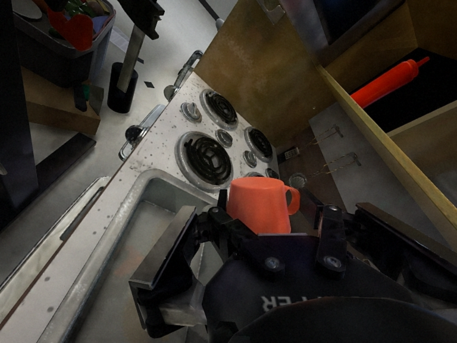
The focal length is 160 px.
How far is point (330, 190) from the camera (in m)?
0.384
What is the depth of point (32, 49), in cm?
52.9
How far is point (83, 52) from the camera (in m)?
0.586
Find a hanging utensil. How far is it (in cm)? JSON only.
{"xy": [299, 180], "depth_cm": 39.7}
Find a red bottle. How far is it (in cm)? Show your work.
Position in the image: (407, 68)
Endpoints: (386, 72), (396, 88)
Span in pixels = sqrt((396 - 386)^2 + (88 - 72)^2) = 19 px
Real span: about 3.4 cm
Distance = focal length * real span / span in pixels = 160 * 3.4 / 19 = 28.6 cm
